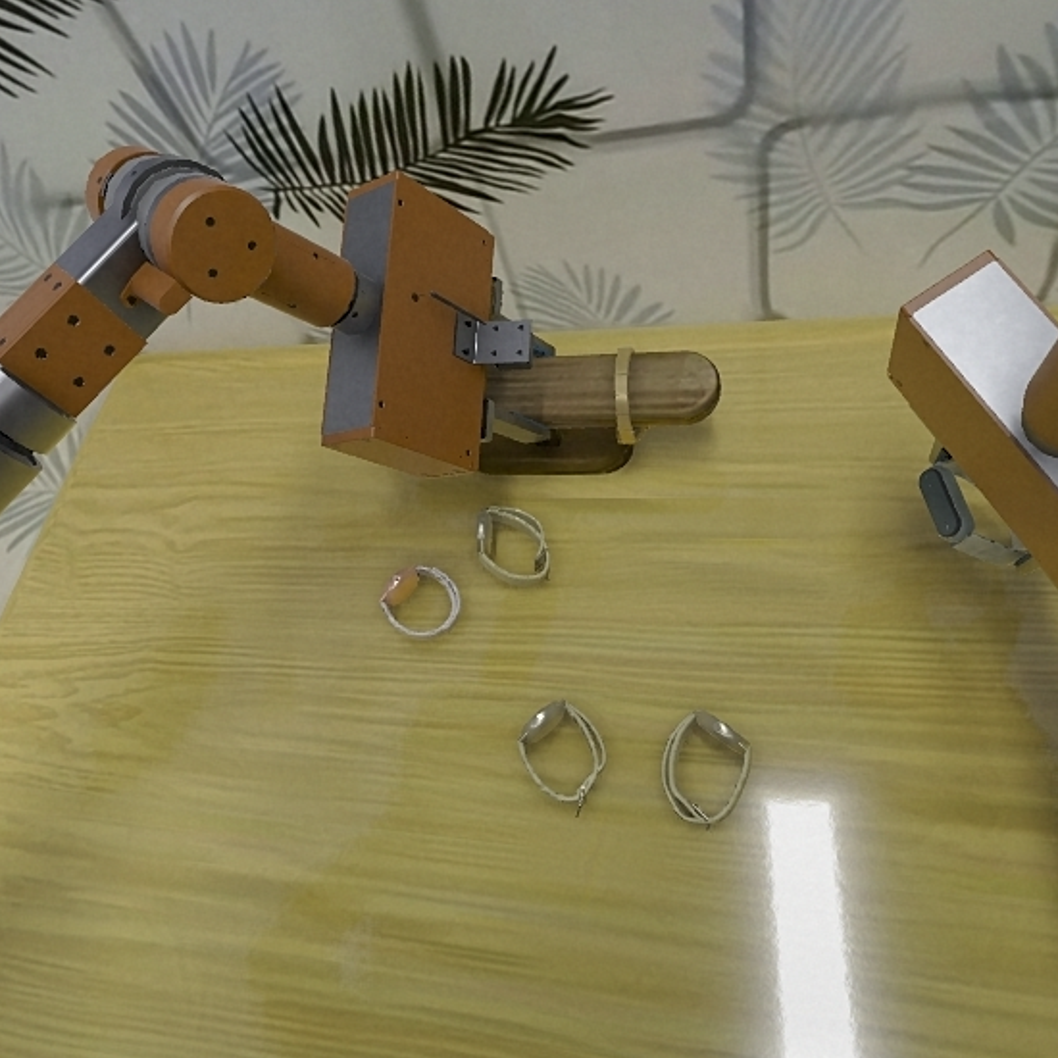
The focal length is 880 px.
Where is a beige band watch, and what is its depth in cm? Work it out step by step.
Position in the image: (716, 724)
Opposite edges: (679, 817), (726, 723)
Span in pixels = √((726 - 679)² + (817 - 723)²) = 105 px
Actual span ≈ 6.0 cm
Distance = focal length · actual span / span in pixels = 880 · 6.0 / 105 = 50.3 cm
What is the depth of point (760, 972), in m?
0.461
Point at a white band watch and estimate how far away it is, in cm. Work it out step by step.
Position in the image: (399, 587)
Opposite edges: (404, 567), (438, 636)
Span in pixels = √((438 - 404)² + (636 - 567)²) = 77 px
Actual span ≈ 5.4 cm
Distance = focal length · actual span / span in pixels = 880 · 5.4 / 77 = 61.7 cm
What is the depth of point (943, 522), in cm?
49.3
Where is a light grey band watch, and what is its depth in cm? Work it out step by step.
Position in the image: (949, 506)
Opposite edges: (925, 470), (1002, 565)
Span in pixels = √((1002 - 925)² + (565 - 470)²) = 122 px
Actual span ≈ 6.8 cm
Distance = focal length · actual span / span in pixels = 880 · 6.8 / 122 = 49.0 cm
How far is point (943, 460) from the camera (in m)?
0.505
